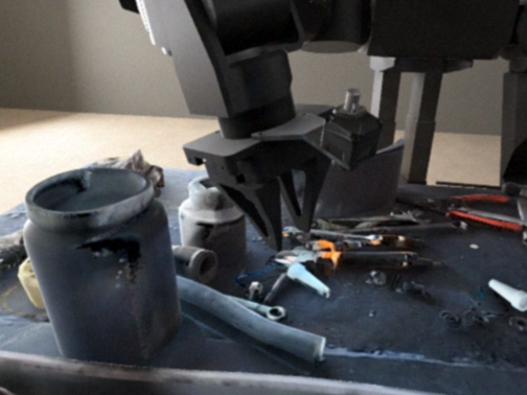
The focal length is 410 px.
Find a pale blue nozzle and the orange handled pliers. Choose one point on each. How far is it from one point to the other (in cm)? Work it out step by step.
Pale blue nozzle: pixel (322, 289), depth ≈ 35.7 cm
Orange handled pliers: pixel (317, 260), depth ≈ 38.7 cm
Offset across the image ≈ 2.3 cm
Depth offset = 38.7 − 35.7 = 3.0 cm
Distance = √(offset across the image² + depth offset²) = √(2.3² + 3.0²) = 3.8 cm
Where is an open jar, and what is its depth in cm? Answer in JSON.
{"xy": [97, 276], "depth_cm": 23.6}
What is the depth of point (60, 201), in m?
0.274
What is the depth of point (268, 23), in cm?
26.0
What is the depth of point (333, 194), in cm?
48.8
